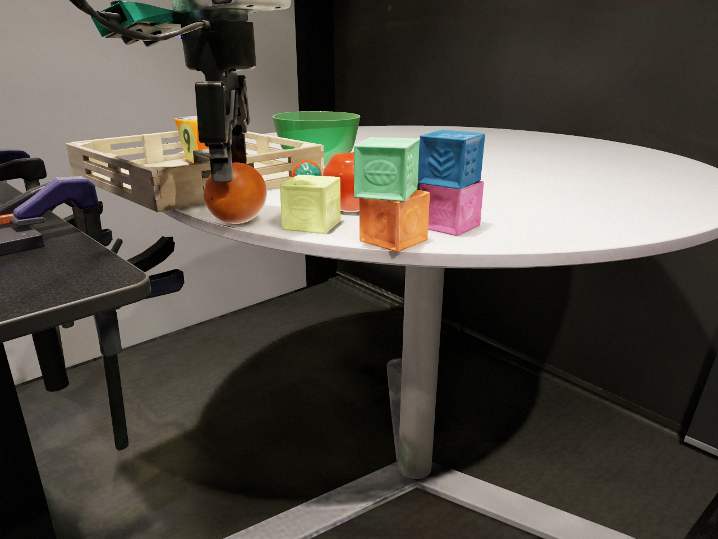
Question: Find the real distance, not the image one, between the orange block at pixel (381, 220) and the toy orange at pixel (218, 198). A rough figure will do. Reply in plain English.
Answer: About 0.2 metres.

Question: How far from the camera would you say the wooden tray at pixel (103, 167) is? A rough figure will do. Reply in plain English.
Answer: Depth: 0.8 metres.

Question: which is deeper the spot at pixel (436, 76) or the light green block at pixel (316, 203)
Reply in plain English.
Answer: The spot at pixel (436, 76), it's more distant.

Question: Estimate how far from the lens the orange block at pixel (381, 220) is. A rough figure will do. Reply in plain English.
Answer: Maybe 0.6 metres.

